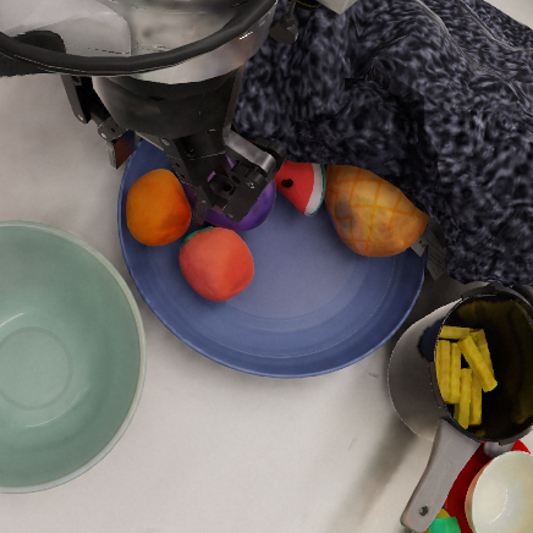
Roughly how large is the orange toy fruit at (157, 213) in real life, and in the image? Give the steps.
True size ≈ 5.4 cm
Edge pixels: (142, 176), (170, 243)
Size in the image = √((170 − 142)² + (243 − 176)²) = 73 px
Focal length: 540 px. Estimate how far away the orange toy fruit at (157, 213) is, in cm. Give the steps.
Depth = focal length × true size ÷ size in the image = 540 × 5.4 ÷ 73 = 39.9 cm
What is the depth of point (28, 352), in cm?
37.1
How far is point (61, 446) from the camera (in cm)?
32.6
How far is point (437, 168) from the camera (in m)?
0.326
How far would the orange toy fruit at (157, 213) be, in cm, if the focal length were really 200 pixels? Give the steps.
Depth = focal length × true size ÷ size in the image = 200 × 5.4 ÷ 73 = 14.8 cm
